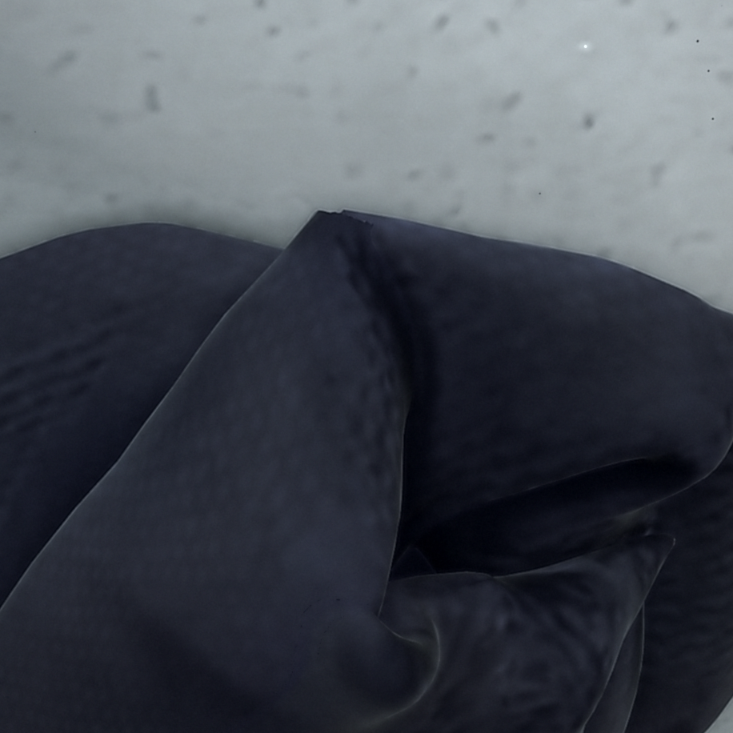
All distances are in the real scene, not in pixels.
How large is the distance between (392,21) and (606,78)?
0.04m

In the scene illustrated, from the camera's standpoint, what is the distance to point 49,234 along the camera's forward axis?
0.17 meters

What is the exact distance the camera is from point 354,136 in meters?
0.17

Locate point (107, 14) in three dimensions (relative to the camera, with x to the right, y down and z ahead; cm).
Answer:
(-4.3, -5.9, 15.9)

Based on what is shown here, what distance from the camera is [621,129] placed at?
16.6 cm

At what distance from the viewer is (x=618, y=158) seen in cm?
16.9

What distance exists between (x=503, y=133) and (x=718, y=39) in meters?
0.04

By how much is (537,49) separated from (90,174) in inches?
3.21

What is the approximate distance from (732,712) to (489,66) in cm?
16.3

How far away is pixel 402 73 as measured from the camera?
0.16 meters

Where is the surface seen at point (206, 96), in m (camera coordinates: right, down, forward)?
(-0.028, -0.047, 0.164)

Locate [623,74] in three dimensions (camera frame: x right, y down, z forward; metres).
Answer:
(0.044, -0.050, 0.163)

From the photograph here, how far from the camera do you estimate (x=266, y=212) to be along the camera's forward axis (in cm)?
17.3

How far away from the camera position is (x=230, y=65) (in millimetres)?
162

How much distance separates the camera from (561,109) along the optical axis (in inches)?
6.50

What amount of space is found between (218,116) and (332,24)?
25 millimetres

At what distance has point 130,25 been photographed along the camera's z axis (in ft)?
0.52

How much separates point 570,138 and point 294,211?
5.1cm
